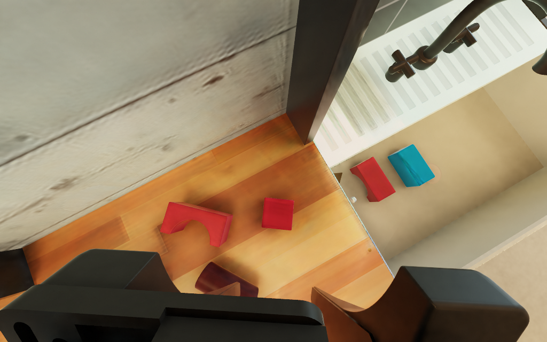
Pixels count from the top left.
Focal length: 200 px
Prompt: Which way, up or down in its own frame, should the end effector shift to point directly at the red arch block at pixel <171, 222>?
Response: Up

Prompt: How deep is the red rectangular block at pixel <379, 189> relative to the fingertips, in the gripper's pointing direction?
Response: Around 16.0 centimetres

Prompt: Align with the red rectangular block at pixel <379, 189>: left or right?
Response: Right

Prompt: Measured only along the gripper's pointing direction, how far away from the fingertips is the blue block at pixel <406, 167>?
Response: Around 17.9 centimetres

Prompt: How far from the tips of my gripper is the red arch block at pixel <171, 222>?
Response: Around 11.6 centimetres

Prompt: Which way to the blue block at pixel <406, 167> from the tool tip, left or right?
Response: Right

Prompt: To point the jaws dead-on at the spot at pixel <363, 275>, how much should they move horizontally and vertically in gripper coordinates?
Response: Right 9.1 centimetres; down 4.5 centimetres

